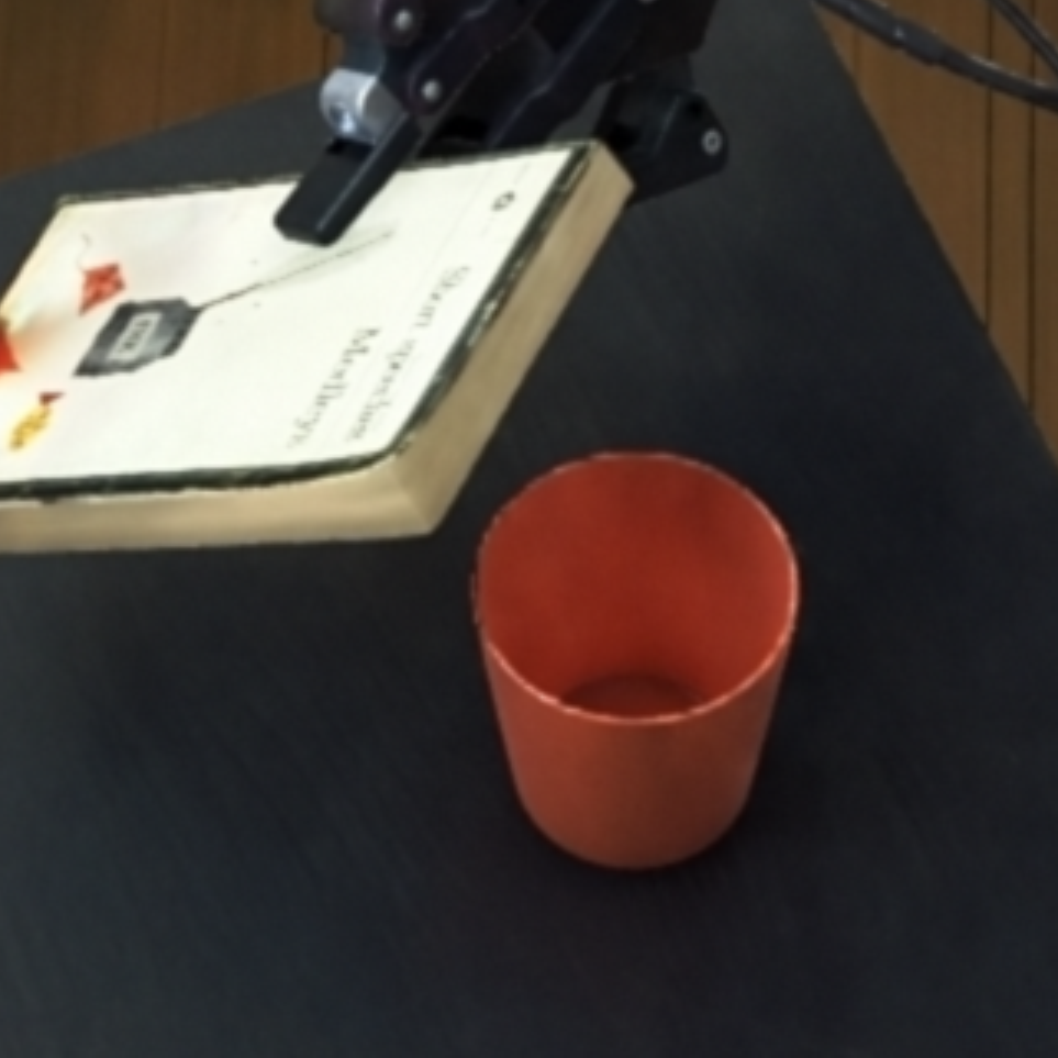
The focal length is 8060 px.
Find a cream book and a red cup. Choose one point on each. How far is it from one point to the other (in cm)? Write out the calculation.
Cream book: at (245, 383), depth ≈ 185.3 cm
Red cup: at (650, 723), depth ≈ 186.1 cm
Offset across the image ≈ 12.2 cm
Depth offset = 186.1 - 185.3 = 0.8 cm
Distance = √(offset across the image² + depth offset²) = √(12.2² + 0.8²) = 12.2 cm
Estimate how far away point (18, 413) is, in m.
1.90
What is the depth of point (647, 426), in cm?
201.3
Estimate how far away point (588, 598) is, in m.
1.94
